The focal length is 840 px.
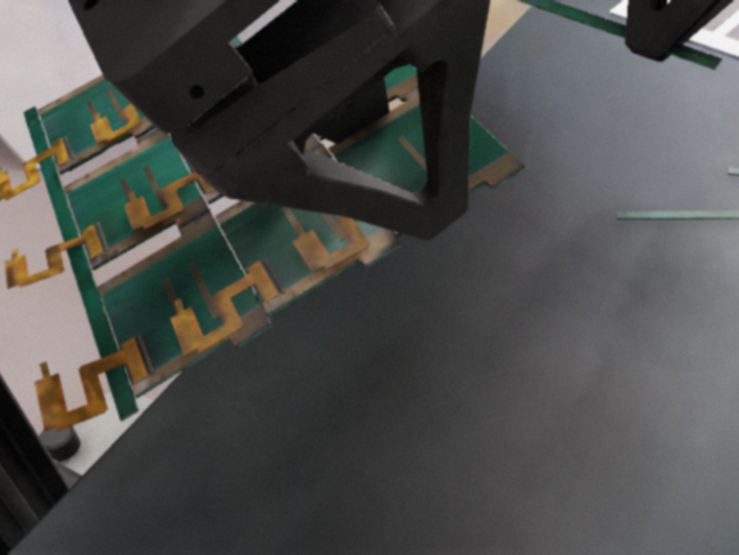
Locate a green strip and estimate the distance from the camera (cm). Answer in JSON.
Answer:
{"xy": [615, 27], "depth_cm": 31.9}

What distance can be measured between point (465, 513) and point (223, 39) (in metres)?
0.200

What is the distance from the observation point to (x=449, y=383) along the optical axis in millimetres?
328

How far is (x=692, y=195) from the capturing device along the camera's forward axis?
396mm

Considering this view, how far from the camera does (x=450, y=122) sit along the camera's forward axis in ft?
0.626

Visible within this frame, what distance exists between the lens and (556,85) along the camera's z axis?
47.8 cm

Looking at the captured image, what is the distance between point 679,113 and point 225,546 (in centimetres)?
32.3

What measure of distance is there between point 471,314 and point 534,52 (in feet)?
0.733

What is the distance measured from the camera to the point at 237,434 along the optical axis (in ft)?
1.051

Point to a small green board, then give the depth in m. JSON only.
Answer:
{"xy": [214, 262], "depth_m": 0.237}

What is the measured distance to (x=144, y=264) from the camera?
24.6 centimetres

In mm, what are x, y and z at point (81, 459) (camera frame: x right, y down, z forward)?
(-335, 212, 996)

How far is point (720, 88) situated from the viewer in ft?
1.512

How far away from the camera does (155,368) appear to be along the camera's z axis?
0.219 metres

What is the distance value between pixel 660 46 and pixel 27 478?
2.217 ft

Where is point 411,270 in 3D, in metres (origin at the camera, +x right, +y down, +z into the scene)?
(0.019, -0.003, 0.377)

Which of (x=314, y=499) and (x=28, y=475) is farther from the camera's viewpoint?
(x=28, y=475)

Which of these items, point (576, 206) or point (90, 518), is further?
point (576, 206)

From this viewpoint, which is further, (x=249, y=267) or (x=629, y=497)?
(x=629, y=497)
